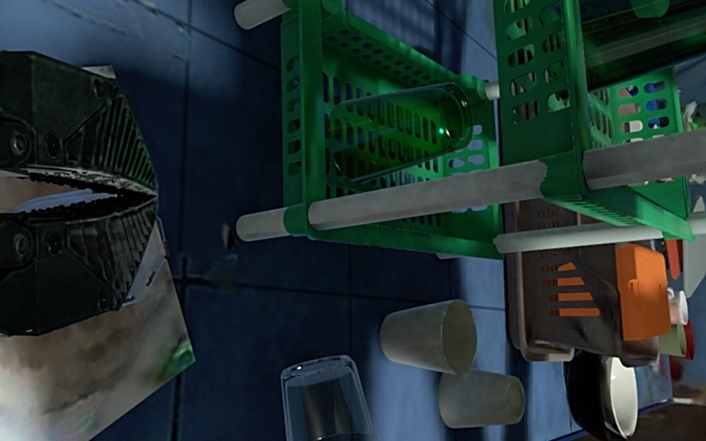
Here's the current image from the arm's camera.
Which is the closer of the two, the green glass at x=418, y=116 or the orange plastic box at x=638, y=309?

The green glass.

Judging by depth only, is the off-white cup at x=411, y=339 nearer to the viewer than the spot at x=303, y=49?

No.

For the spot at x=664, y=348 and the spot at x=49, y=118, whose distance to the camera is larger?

The spot at x=664, y=348.

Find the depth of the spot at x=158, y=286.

41.4cm.

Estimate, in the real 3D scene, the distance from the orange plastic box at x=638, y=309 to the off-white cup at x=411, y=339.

33.3cm.

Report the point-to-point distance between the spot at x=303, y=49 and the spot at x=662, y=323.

57.4cm.

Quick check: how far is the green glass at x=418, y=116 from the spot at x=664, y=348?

131.0cm.

